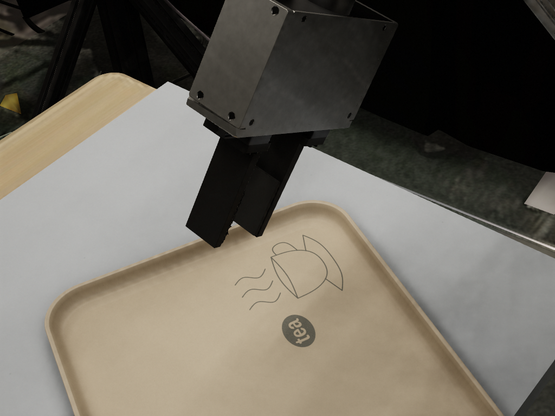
**Question:** distance camera the spot at [368, 303]
A: 711 mm B: 1078 mm
**Answer:** A

**Question:** Which of these is closer to the viewer: the spot at [338, 343] or the spot at [38, 7]?
A: the spot at [38, 7] B: the spot at [338, 343]
**Answer:** B

**Question:** Of the spot at [70, 277] and the spot at [28, 73], which sits deeper in the scene?
A: the spot at [70, 277] B: the spot at [28, 73]
**Answer:** B

**Question:** Depth estimate for the spot at [406, 228], please.
A: 1386 mm B: 773 mm C: 431 mm
**Answer:** B

**Question:** Using depth, how far is the spot at [28, 73] from the spot at [338, 343]?
A: 371 mm B: 1694 mm C: 792 mm D: 3622 mm
**Answer:** B

